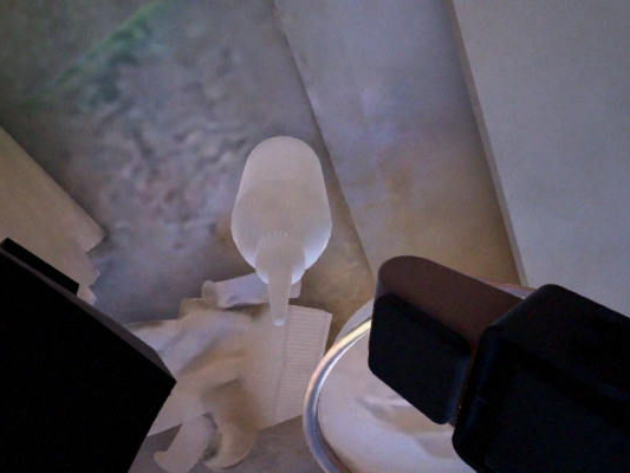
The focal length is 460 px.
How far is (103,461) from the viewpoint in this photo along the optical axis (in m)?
0.016

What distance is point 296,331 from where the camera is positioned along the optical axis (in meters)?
0.254

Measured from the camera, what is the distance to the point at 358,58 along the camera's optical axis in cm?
19.7

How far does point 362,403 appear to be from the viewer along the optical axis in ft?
0.752

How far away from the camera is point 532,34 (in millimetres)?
186

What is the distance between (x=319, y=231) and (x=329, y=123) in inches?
2.83

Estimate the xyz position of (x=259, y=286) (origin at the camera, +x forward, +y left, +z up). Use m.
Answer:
(0.237, 0.029, -0.026)

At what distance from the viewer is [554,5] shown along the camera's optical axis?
18.1 cm

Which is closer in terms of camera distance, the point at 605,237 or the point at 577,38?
the point at 577,38

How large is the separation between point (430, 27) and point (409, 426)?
18.3 cm

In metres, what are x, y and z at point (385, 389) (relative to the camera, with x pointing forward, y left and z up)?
(0.225, -0.034, -0.074)

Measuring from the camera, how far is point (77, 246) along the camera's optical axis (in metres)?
0.224

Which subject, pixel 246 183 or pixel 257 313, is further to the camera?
pixel 257 313

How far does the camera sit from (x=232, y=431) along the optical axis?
27.3cm

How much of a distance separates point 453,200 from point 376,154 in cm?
4.6

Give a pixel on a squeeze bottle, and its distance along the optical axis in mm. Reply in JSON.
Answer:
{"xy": [292, 203], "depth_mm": 153}

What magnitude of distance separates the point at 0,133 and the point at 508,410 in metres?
0.229

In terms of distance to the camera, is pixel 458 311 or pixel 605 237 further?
pixel 605 237
